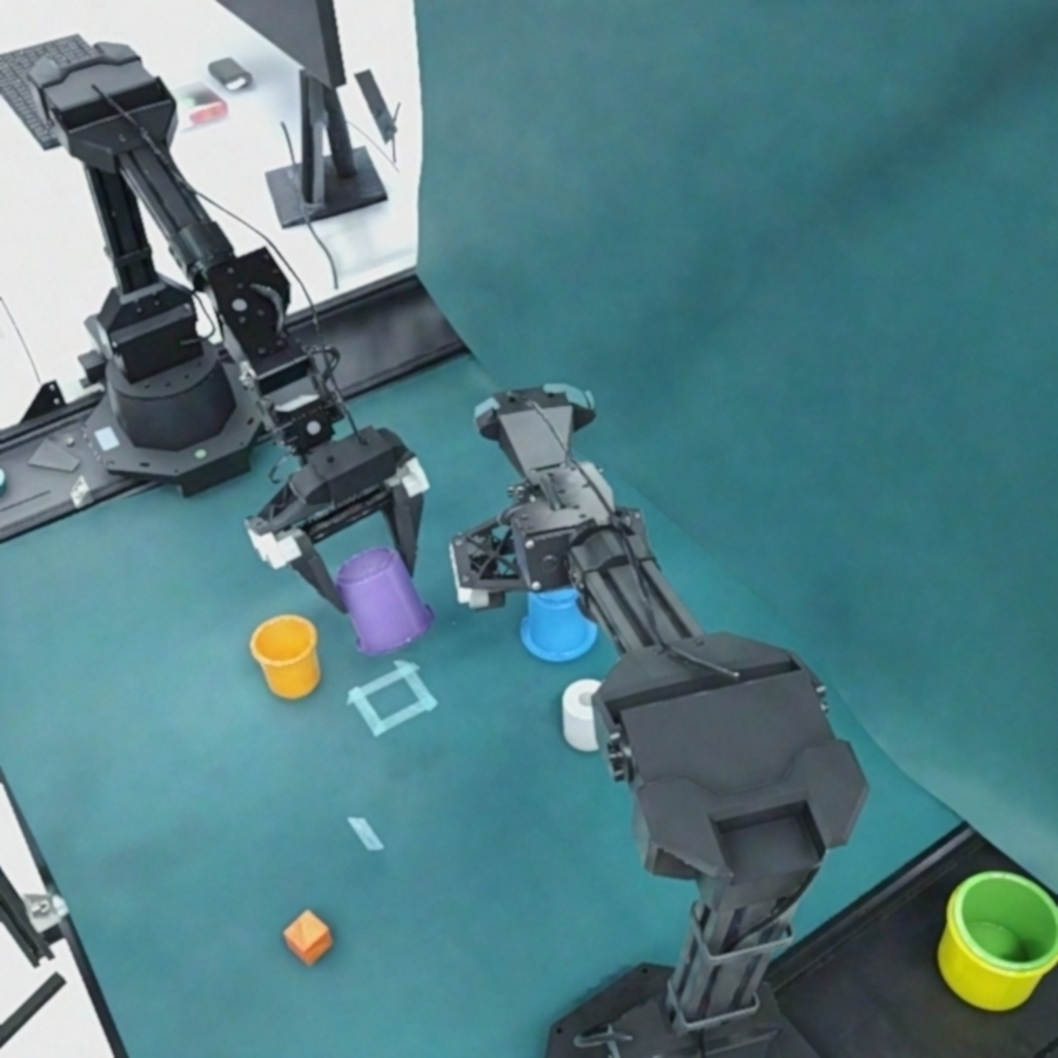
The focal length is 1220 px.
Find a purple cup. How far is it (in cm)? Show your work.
Pixel: (371, 580)
Opposite edges: (349, 616), (413, 584)
Size in the image = √((413 - 349)² + (616 - 584)²) = 72 px
Real size ≈ 6.1 cm
Depth = focal length · real size / size in the image = 1220 · 6.1 / 72 = 103.4 cm
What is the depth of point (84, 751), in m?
1.134
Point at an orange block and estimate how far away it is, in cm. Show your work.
Pixel: (309, 938)
Opposite edges: (293, 923), (322, 951)
Size in the image = √((322 - 293)² + (951 - 923)²) = 40 px
Real size ≈ 3.3 cm
Depth = focal length · real size / size in the image = 1220 · 3.3 / 40 = 100.7 cm
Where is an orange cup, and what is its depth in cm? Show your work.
Pixel: (295, 638)
Opposite edges: (272, 618), (308, 691)
Size in the image = √((308 - 272)² + (691 - 618)²) = 81 px
Real size ≈ 7.7 cm
Depth = focal length · real size / size in the image = 1220 · 7.7 / 81 = 116.0 cm
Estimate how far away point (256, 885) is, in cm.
102.9
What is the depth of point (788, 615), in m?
1.203
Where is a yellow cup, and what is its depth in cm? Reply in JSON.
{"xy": [998, 923], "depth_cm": 96.2}
